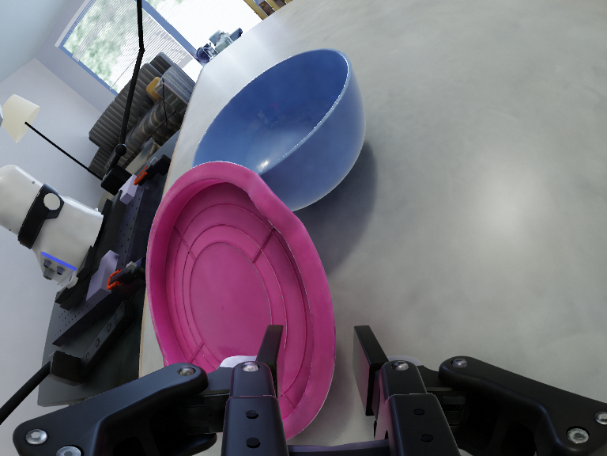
Which is at a greater distance from the camera, the spot at (144, 326) or the spot at (539, 199)? Reply in plain English.
the spot at (144, 326)

At what distance from the camera does the spot at (23, 227) appear? I need it in cm. Reply in plain English.
Looks like 34.6 cm.

what depth is the spot at (134, 329) at
I need it in cm. Reply in plain English.
That's 34.8 cm.

